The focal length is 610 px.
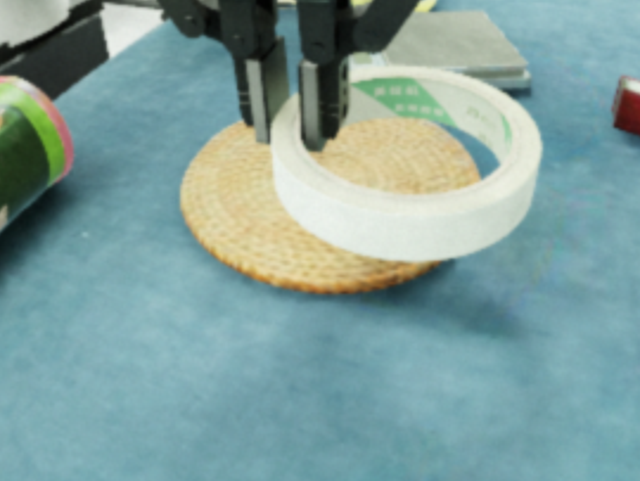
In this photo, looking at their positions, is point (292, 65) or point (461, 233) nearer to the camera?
point (461, 233)

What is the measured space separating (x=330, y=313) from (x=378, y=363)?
0.03 metres

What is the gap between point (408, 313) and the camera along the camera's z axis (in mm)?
259

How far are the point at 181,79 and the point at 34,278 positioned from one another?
207 millimetres

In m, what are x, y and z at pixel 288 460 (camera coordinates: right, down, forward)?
(-0.009, 0.078, 0.208)

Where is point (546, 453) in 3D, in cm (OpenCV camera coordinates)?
(8.5, 7.9, 20.7)

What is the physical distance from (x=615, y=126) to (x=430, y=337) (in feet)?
0.71

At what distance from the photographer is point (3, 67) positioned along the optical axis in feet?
1.51

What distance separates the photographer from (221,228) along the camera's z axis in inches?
11.45

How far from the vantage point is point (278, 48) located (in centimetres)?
21.5

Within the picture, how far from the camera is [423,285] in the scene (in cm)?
27.1

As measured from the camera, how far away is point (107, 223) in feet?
1.00

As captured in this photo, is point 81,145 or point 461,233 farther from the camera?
point 81,145

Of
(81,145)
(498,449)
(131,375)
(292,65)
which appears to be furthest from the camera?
(292,65)

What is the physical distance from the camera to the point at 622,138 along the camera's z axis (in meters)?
0.36

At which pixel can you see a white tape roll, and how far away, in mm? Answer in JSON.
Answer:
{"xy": [494, 216], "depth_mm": 189}

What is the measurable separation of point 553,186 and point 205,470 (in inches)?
9.17

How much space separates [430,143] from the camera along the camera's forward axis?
341 mm
